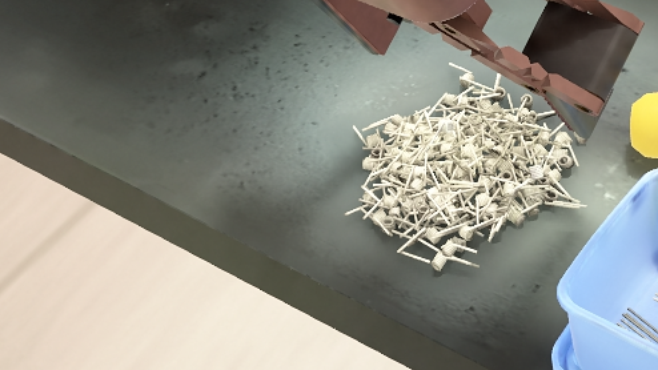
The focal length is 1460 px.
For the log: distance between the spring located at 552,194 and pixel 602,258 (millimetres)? 66
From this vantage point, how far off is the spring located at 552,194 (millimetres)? 540
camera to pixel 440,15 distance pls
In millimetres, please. 405
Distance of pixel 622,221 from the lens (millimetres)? 480
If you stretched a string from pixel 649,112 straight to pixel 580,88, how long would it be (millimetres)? 118
